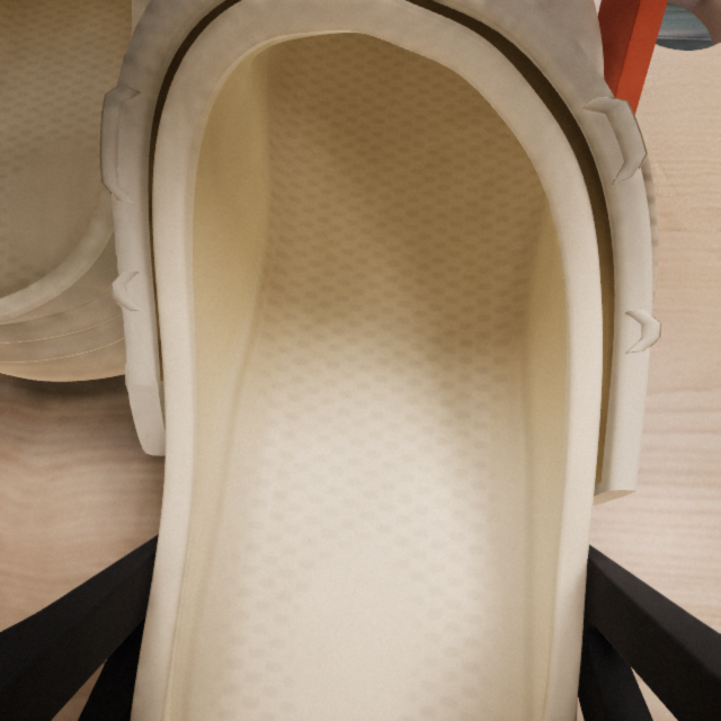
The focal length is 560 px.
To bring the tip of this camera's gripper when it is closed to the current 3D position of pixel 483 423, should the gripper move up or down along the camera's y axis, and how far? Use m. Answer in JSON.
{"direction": "up", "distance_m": 0.025}

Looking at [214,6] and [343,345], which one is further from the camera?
[343,345]

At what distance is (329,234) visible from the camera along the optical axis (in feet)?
0.484

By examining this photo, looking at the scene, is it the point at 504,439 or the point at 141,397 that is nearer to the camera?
the point at 141,397

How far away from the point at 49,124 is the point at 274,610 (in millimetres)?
151

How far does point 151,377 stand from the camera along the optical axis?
0.313 ft

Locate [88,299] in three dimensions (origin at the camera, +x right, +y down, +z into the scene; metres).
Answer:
(-0.064, -0.014, 0.132)

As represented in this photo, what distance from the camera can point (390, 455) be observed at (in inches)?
4.98

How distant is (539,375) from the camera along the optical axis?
0.115 metres

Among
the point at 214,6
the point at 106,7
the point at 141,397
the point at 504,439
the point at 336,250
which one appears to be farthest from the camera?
the point at 106,7

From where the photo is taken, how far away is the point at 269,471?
125 mm

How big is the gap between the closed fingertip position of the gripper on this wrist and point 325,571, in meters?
0.014

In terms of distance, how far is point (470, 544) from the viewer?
120 millimetres

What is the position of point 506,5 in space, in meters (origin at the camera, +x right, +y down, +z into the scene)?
(0.018, -0.043, 0.068)

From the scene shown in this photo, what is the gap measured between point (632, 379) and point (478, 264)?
6.3 centimetres

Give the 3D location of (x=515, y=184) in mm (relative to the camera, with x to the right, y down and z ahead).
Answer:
(41, -47, 150)

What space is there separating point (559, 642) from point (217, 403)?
0.244 ft

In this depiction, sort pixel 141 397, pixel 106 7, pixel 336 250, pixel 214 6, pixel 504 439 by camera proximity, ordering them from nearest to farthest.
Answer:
pixel 214 6 → pixel 141 397 → pixel 504 439 → pixel 336 250 → pixel 106 7

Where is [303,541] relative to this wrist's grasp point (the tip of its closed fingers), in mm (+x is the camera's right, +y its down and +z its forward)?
(-14, -1, 11)

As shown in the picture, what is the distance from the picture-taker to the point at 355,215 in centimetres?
15.0

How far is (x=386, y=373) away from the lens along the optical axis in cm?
13.4

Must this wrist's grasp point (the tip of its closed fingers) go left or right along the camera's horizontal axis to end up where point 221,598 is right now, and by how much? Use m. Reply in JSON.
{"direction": "left", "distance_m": 0.030}

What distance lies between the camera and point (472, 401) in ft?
0.428

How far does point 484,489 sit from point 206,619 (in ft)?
0.207

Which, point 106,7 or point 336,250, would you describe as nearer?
point 336,250

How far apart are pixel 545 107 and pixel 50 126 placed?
151mm

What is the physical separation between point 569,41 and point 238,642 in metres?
0.118
